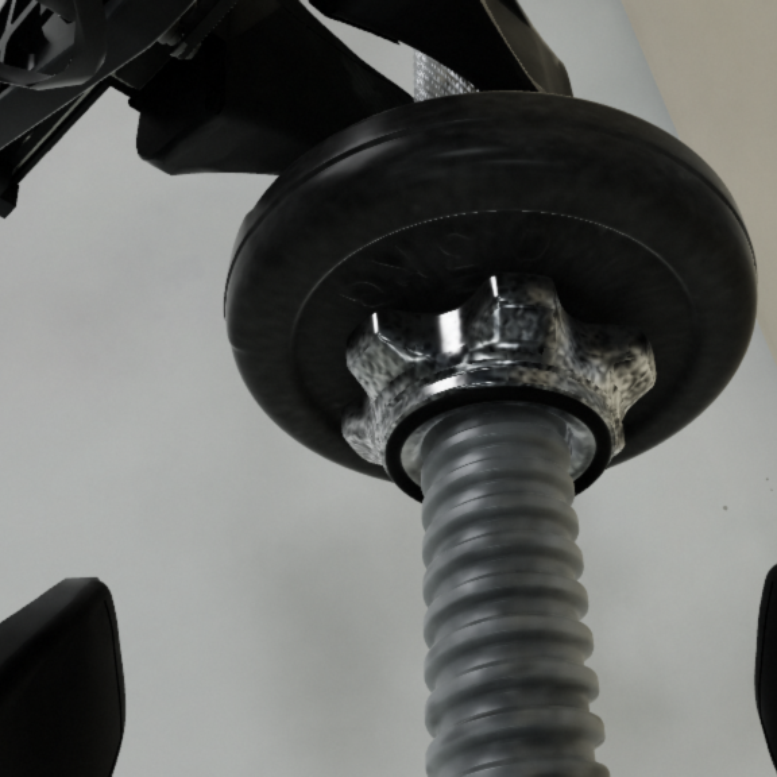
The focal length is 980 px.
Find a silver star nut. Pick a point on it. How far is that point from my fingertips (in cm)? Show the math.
Where the fingertips would meet: pixel (443, 640), depth: about 12.2 cm
Silver star nut: pixel (460, 344), depth: about 14.9 cm
Ahead = object depth - fingertip depth = 14.9 - 12.2 = 2.7 cm
Right of the fingertips: about 0.2 cm
Down from the fingertips: about -3.8 cm
Distance = sqrt(ahead^2 + right^2 + down^2) = sqrt(2.7^2 + 0.2^2 + (-3.8)^2) = 4.7 cm
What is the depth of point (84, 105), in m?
0.20
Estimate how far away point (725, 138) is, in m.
0.57
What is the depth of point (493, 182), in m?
0.14
